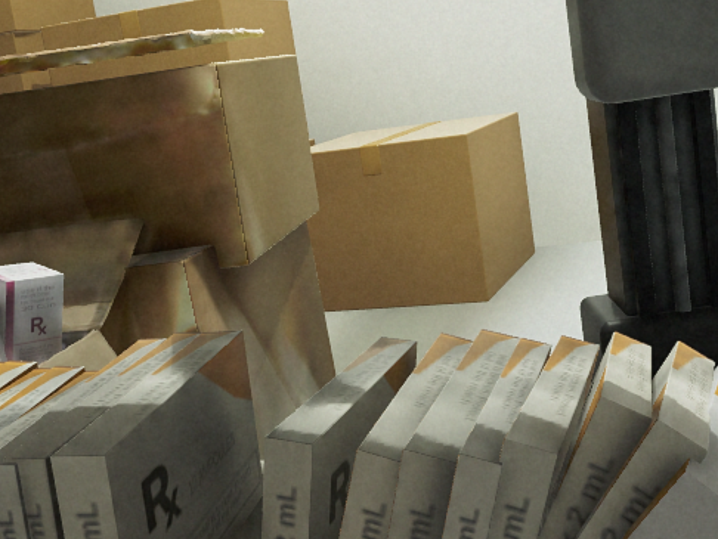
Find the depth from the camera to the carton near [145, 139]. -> 4.5 feet
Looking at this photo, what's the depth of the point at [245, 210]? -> 4.5 feet
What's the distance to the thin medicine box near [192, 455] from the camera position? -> 1.4 feet
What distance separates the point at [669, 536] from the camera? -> 1.0 feet
